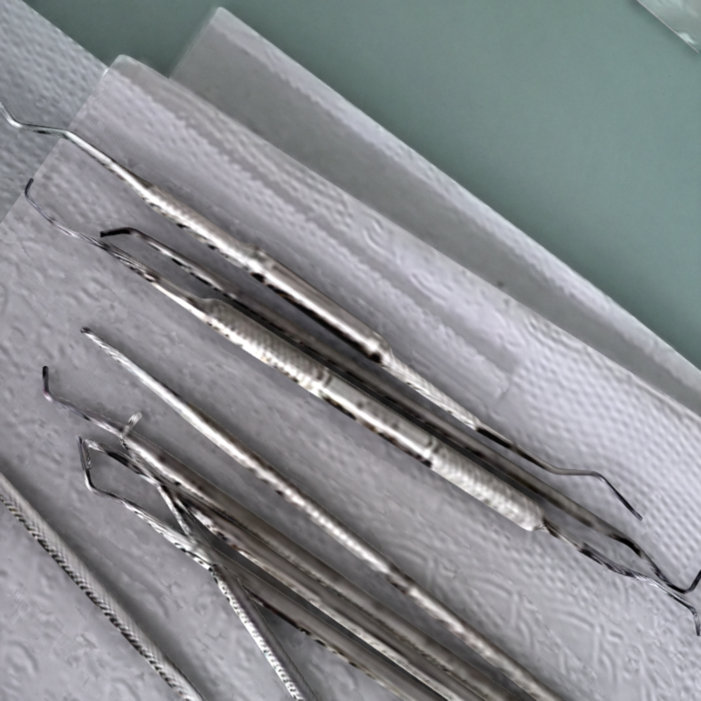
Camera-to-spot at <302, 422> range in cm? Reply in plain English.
The camera is 44.3 centimeters from the spot at <302, 422>.
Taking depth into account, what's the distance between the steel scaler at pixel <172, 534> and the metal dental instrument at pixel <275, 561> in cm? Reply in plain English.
Somewhere around 2.2 centimeters.
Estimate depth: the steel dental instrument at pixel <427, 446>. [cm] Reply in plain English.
Somewhere near 44.8 centimeters.
